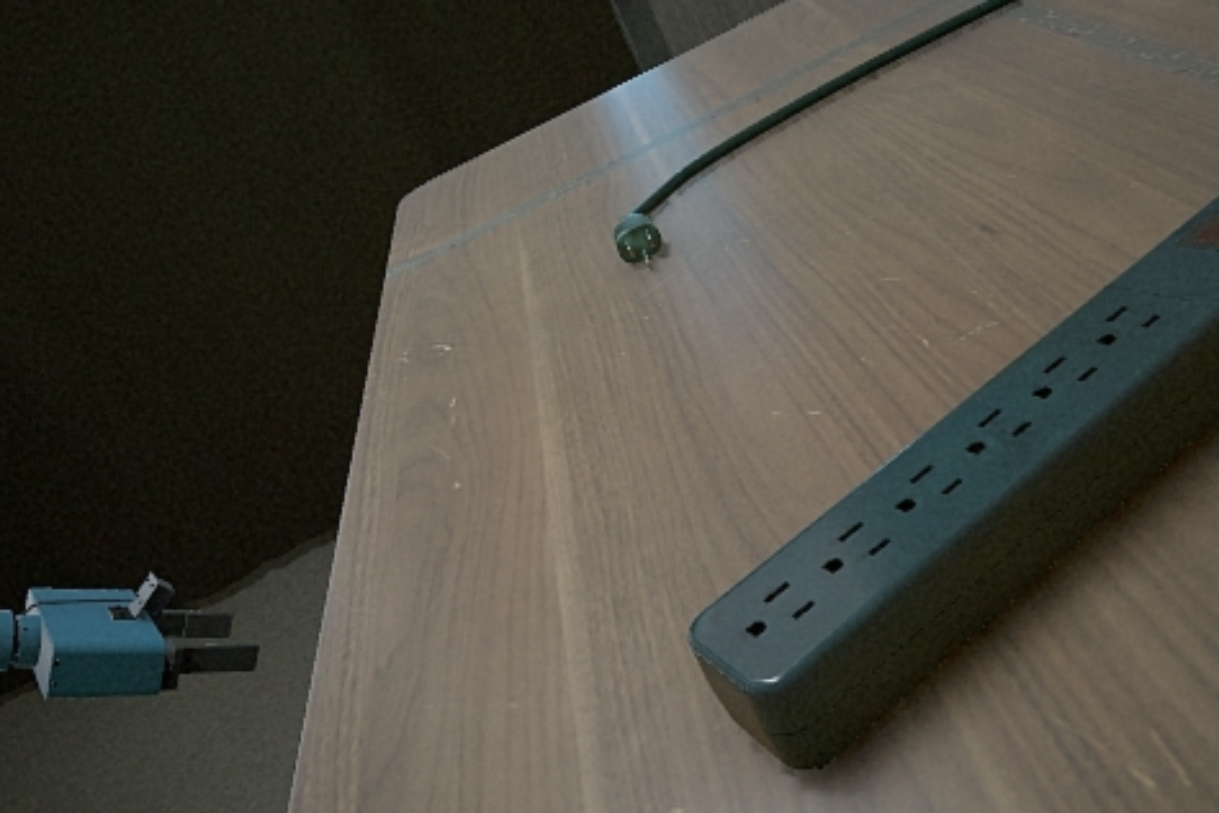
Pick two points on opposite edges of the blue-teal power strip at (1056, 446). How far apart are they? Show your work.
Real span ≈ 5.5 cm
Edge pixels: (993, 375), (1113, 511)
Apparent span = √((1113 - 993)² + (511 - 375)²) = 181 px
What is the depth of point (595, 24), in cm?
214.8
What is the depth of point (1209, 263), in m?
0.360
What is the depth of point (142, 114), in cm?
207.9
